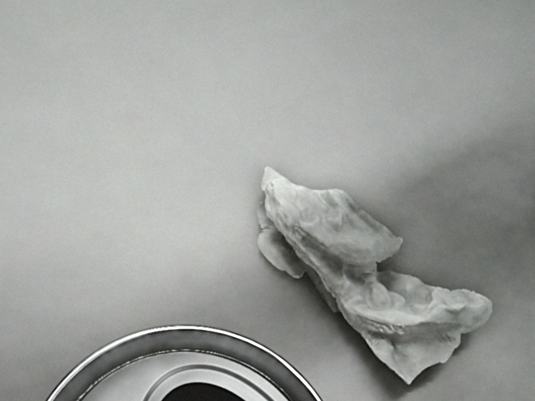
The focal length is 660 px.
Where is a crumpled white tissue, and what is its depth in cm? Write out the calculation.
Location: (384, 309)
Opposite edges: (261, 202), (455, 347)
Span in the image = √((455 − 261)² + (347 − 202)²) = 242 px
Actual span ≈ 9.3 cm
Depth = focal length × actual span / span in the image = 660 × 9.3 / 242 = 25.4 cm
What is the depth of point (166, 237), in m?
0.28
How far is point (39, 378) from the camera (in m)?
0.26
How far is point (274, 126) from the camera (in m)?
0.30
